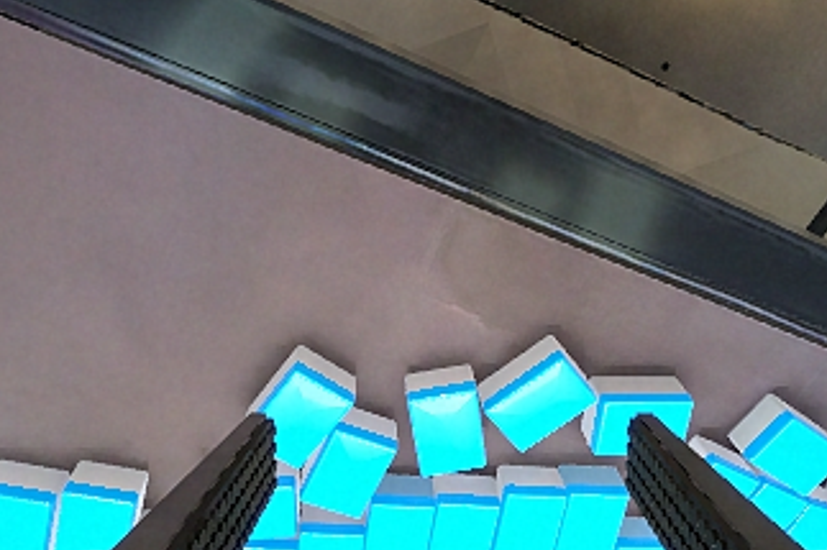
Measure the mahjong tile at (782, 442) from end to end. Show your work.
Real span ≈ 5.7 cm
Edges: (750, 412), (824, 480)
Span in the image = √((824 − 750)² + (480 − 412)²) = 100 px
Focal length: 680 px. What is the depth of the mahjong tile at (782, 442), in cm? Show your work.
Depth = focal length × real span / span in the image = 680 × 5.7 / 100 = 38.8 cm
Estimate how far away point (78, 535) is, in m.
0.357
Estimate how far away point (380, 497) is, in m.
0.375
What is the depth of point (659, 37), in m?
0.733
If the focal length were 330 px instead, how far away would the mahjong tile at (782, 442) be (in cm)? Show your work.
Depth = focal length × real span / span in the image = 330 × 5.7 / 100 = 18.8 cm
